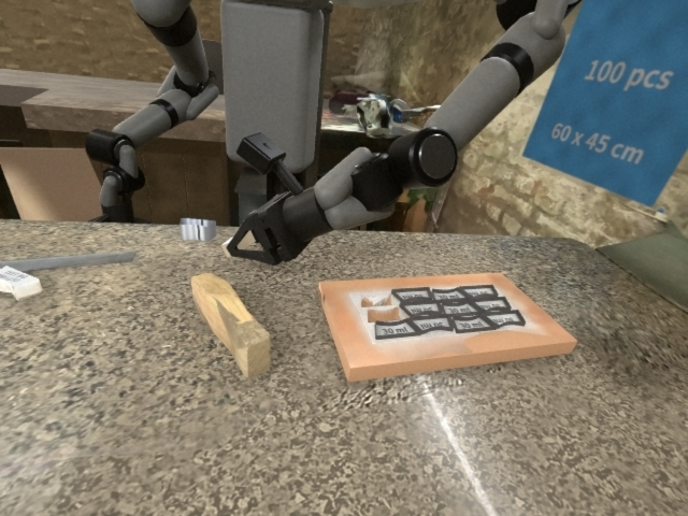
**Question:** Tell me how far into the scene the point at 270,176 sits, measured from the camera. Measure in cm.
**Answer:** It's roughly 86.7 centimetres from the lens.

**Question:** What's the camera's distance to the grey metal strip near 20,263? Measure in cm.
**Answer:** That's 43.3 centimetres.

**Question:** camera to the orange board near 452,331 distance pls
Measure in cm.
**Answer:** Estimated at 39.1 centimetres.

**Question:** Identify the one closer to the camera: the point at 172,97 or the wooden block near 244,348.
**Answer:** That would be the wooden block near 244,348.

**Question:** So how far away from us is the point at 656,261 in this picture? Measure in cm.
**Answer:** It's 65.0 centimetres away.

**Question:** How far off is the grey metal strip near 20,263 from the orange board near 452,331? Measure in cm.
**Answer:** Roughly 50.5 centimetres.

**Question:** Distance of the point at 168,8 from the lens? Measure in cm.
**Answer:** Maybe 60.2 centimetres.

